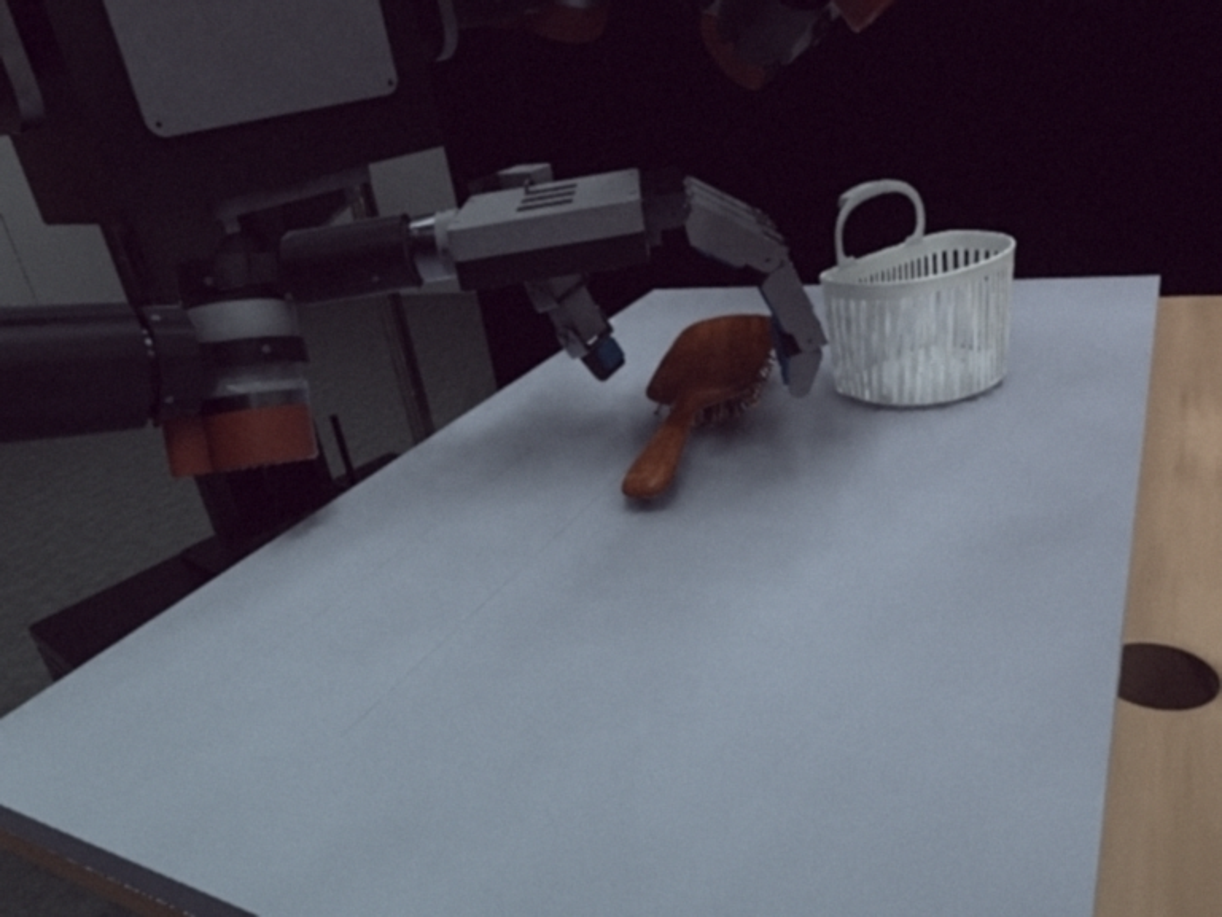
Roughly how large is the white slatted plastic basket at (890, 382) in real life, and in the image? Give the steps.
True span ≈ 12.6 cm
Edges: (822, 288), (1010, 300)
Apparent span = sqrt((1010 - 822)^2 + (300 - 288)^2) = 188 px
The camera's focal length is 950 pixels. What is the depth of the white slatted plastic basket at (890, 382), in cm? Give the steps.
Depth = focal length * true span / apparent span = 950 * 12.6 / 188 = 63.7 cm
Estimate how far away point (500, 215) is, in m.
0.557
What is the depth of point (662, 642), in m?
0.453
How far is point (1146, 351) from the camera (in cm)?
67.9
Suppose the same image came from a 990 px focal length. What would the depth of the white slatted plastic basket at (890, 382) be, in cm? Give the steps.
Depth = focal length * true span / apparent span = 990 * 12.6 / 188 = 66.4 cm
